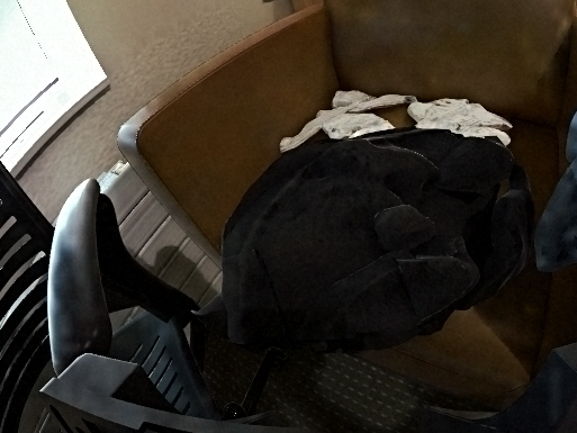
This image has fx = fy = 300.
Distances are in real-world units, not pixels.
**Can you estimate how far the spot at 303,310 is from the spot at 378,276? A rough figure will do.**
8 centimeters.

**Check which of the spot at 303,310 and the white sock located at 447,104 is farther from the camera.**
The white sock located at 447,104.

**does the black office chair located at 92,263 exceed 9 centimeters in distance from the camera**
Yes.

